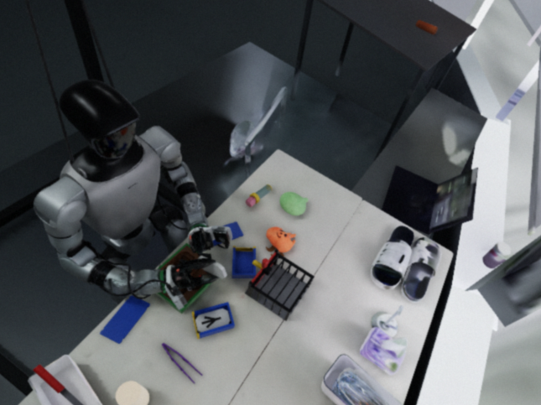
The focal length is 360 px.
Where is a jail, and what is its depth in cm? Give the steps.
Pixel: (287, 293)
Edge pixels: (264, 306), (293, 262)
Span in pixels = sqrt((293 - 264)^2 + (306 - 262)^2) = 53 px
True span: about 15.4 cm
Distance = focal length * true span / span in pixels = 360 * 15.4 / 53 = 104.6 cm
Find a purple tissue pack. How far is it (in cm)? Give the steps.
Pixel: (377, 347)
Edge pixels: (364, 340), (403, 359)
Span in pixels = sqrt((403 - 364)^2 + (359 - 340)^2) = 43 px
True span: about 11.9 cm
Distance = focal length * true span / span in pixels = 360 * 11.9 / 43 = 99.6 cm
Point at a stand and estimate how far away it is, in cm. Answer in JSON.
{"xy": [380, 323], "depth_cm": 111.9}
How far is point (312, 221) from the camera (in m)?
1.29
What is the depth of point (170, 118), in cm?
252.8
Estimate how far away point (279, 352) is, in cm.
100.4
